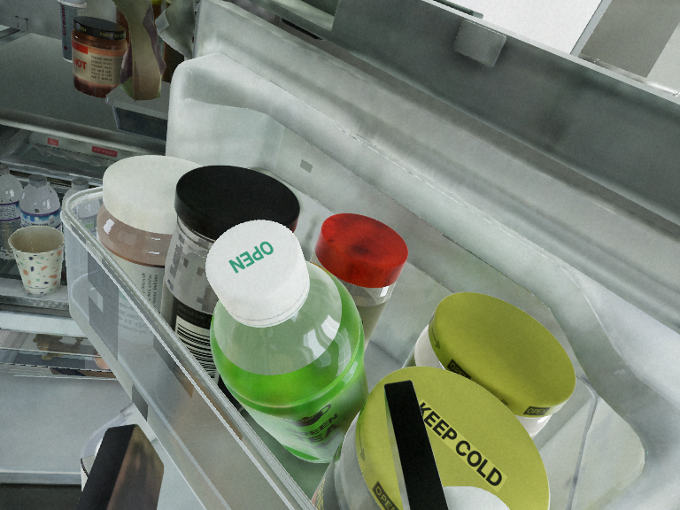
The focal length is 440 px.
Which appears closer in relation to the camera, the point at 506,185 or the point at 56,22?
the point at 506,185

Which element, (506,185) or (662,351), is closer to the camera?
(662,351)

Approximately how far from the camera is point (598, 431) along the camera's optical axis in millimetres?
243

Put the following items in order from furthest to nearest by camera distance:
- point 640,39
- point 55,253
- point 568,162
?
point 640,39 > point 55,253 > point 568,162

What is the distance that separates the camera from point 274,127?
39.8 cm

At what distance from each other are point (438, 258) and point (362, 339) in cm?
17.0

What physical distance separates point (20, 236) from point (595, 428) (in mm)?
927

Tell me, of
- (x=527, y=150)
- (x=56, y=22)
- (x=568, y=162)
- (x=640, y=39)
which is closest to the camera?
(x=568, y=162)

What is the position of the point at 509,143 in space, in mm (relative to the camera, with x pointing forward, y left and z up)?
(319, -123, 81)

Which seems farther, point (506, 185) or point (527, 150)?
point (527, 150)

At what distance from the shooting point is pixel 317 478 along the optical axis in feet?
0.947

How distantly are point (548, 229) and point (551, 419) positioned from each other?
7.14 inches

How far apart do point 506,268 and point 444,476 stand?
10.1cm

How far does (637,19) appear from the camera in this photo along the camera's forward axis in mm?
1025

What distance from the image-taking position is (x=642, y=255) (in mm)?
185

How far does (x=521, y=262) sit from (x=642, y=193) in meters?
0.057

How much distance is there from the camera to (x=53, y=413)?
86.4 cm

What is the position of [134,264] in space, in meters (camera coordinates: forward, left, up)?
(0.273, 0.128, -0.006)

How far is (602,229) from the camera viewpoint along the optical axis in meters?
0.192

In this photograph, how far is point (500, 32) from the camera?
0.209m

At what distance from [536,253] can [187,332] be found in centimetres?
18.4

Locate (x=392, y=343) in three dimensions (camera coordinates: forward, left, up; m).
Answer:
(0.392, -0.047, -0.079)

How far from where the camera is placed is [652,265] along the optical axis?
18.3cm
